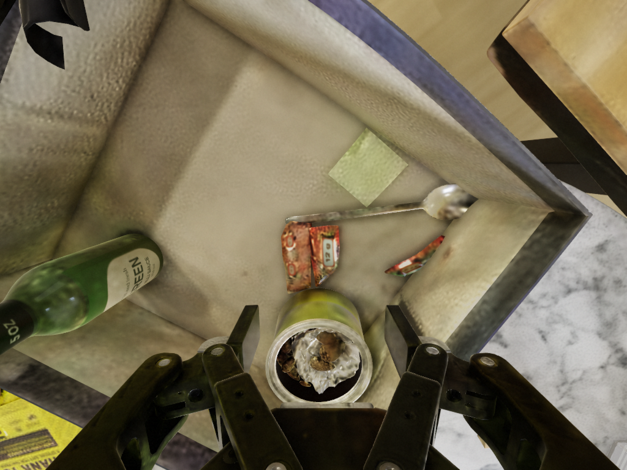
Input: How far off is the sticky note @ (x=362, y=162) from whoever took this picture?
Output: 25.0 centimeters
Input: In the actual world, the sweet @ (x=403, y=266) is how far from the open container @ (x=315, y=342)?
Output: 10.7 centimeters
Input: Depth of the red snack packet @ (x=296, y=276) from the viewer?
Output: 27.3 centimeters
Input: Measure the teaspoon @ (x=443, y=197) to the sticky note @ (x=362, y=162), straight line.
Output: 8.1 centimeters
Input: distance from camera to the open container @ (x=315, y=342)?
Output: 25.6 centimeters
